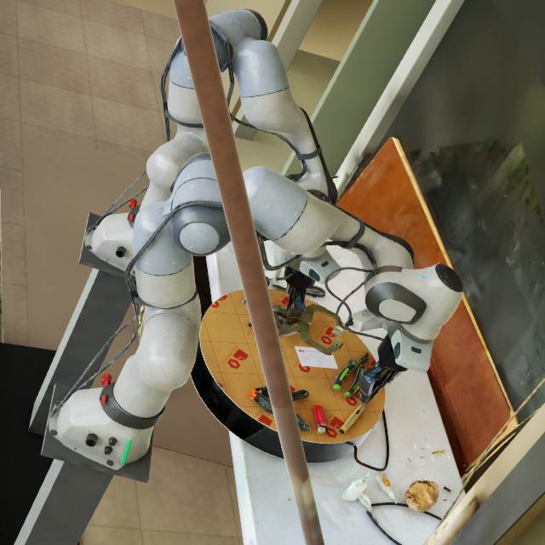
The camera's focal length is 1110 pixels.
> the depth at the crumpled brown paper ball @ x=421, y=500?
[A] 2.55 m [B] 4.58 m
A
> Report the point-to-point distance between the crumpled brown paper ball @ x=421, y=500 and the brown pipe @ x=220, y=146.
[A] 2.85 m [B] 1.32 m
B
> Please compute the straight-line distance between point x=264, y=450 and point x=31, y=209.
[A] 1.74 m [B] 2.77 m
A
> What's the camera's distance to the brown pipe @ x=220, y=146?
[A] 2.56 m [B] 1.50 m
B
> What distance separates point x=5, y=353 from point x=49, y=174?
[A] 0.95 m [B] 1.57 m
A
